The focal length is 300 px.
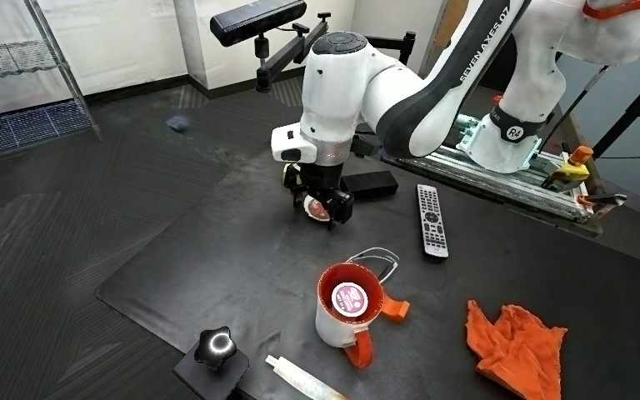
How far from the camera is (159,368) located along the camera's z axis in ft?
3.690

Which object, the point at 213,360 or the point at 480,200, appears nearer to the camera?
the point at 213,360

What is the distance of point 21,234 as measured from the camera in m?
1.463

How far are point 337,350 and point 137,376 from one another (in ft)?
3.418

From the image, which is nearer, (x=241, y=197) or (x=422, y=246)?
(x=422, y=246)

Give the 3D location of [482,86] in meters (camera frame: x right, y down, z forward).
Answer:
(0.718, -0.504, 1.323)

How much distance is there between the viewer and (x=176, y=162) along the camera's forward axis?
77.08 inches

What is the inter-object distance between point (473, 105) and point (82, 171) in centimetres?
215.2

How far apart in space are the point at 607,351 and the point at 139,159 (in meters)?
2.249

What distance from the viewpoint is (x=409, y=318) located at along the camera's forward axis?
502 mm

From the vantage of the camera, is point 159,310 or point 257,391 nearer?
point 257,391

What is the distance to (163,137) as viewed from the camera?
2133mm

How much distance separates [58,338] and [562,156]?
6.229ft

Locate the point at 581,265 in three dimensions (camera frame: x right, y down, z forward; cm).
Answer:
(54.7, 13.7, 62.6)

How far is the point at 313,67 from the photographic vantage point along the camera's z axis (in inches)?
15.12

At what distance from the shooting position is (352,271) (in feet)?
1.441

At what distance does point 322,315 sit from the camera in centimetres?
40.3
